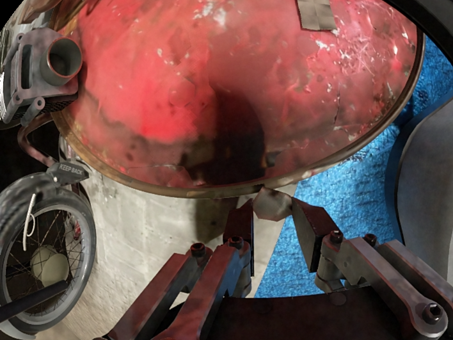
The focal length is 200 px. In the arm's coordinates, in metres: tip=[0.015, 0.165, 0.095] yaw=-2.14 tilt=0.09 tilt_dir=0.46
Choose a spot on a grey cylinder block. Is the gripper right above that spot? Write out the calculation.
Grey cylinder block: at (39, 94)
Where the gripper would land: (270, 177)
Gap right in the image ≈ -0.239 m
Gap up in the image ≈ 0.119 m
Image right, in the arm's axes = (cos(yaw), sin(yaw)) = (cos(-2.14), sin(-2.14)) = (-0.539, -0.842)
Image up, in the arm's axes = (-sin(yaw), cos(yaw)) = (0.842, -0.539)
Move = gap right × image right + gap up × image up = -0.239 × (-0.539, -0.842) + 0.119 × (0.842, -0.539) = (0.229, 0.137) m
New position = tip + move = (0.015, 0.165) + (0.229, 0.137) = (0.244, 0.302) m
Distance to move = √(0.229² + 0.137²) = 0.267 m
Lined up (within 0.02 m)? 0.267 ≥ 0.02, so no
